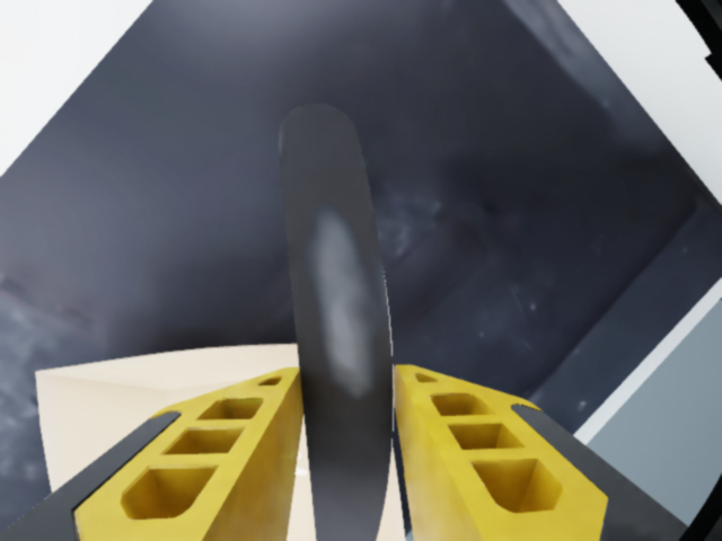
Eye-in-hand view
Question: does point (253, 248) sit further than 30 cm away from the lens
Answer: No

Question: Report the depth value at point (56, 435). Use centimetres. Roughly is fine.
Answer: 13 cm

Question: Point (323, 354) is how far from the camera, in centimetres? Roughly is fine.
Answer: 9 cm

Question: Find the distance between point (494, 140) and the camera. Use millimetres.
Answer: 170 mm

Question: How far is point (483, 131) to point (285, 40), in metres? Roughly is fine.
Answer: 0.11 m

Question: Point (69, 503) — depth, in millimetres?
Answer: 42 mm

